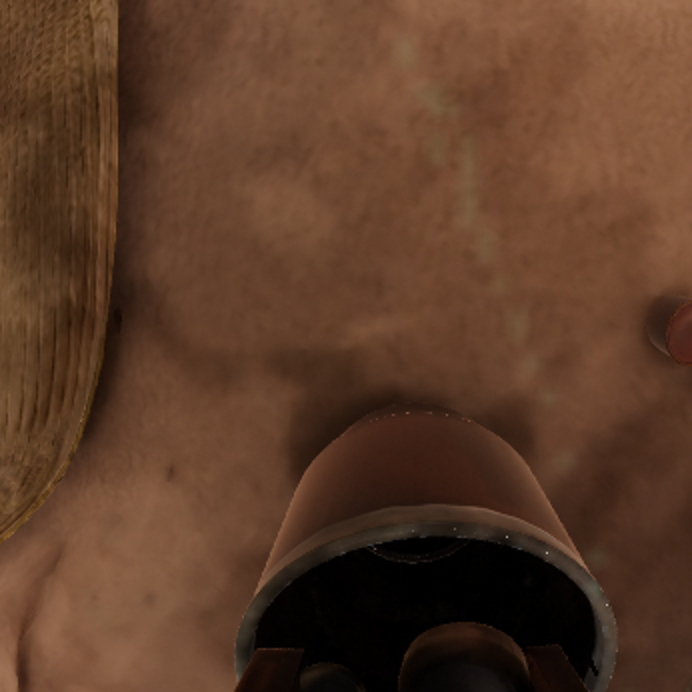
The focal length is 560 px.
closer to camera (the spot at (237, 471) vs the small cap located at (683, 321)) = small cap located at (683, 321)
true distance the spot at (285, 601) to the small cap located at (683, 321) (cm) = 13.3
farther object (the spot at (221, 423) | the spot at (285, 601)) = spot at (221, 423)
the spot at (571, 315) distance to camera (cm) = 16.0
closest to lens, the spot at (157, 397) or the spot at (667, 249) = spot at (667, 249)
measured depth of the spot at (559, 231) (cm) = 15.6
